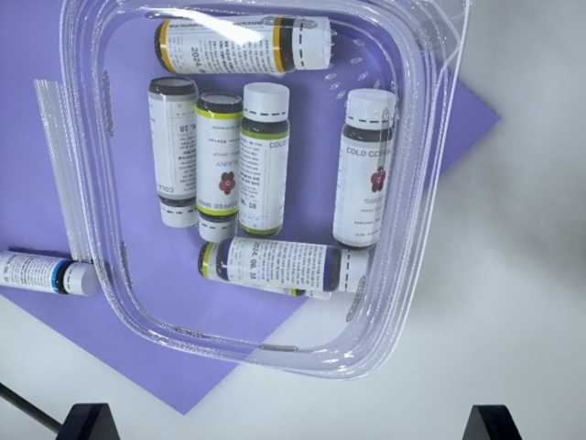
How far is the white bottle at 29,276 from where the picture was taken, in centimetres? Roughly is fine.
Around 30 centimetres.

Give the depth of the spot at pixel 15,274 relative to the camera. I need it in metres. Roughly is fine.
Around 0.30 metres.

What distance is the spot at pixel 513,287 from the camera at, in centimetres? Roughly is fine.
Around 25 centimetres.

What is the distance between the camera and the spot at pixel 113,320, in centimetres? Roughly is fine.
Around 33 centimetres.

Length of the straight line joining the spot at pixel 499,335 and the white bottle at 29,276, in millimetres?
Around 303 millimetres.

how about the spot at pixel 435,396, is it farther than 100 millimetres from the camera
Yes.

